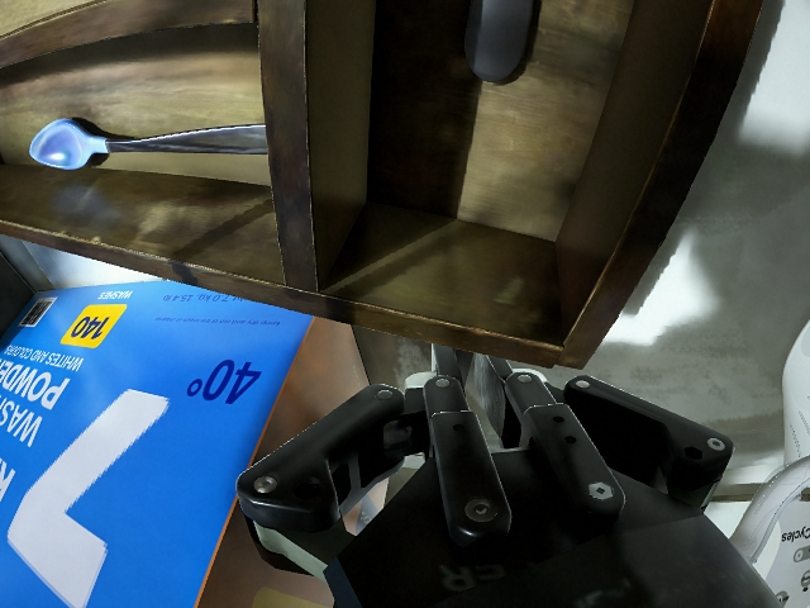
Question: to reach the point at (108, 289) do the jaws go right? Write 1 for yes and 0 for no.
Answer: 0

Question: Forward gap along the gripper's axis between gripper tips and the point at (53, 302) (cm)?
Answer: 5.2 centimetres.

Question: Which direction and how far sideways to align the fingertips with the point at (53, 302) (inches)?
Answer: 10.3 inches to the left.

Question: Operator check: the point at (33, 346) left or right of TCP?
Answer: Left.

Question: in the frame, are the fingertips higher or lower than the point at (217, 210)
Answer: Lower.

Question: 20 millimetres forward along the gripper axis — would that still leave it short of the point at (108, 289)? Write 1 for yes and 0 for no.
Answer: 1

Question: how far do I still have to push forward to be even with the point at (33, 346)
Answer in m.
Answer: 0.010 metres.

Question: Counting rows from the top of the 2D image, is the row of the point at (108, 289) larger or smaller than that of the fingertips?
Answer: Smaller.

